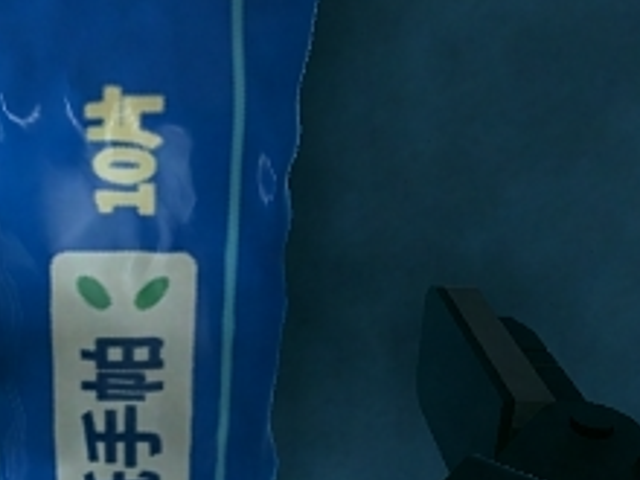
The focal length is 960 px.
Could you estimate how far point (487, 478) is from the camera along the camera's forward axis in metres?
0.098

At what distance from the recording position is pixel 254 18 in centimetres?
12.6

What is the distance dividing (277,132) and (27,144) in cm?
3.3

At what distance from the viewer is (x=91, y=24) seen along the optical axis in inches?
4.81

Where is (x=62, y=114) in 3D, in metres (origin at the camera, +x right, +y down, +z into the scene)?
(-0.033, -0.016, 0.119)

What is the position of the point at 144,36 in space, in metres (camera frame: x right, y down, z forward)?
(-0.023, -0.026, 0.122)

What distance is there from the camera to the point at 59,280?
0.128 metres

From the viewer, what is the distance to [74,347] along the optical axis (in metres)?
0.133

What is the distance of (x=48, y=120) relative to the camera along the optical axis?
0.394 ft

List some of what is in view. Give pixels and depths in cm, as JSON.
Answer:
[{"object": "blue tissue pack", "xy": [103, 225], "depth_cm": 12.6}]

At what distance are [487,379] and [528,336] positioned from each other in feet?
0.073

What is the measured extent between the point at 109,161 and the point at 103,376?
0.106 feet

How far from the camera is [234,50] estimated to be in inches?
4.89

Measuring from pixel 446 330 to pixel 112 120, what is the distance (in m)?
0.060

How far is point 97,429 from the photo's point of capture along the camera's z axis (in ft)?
0.453
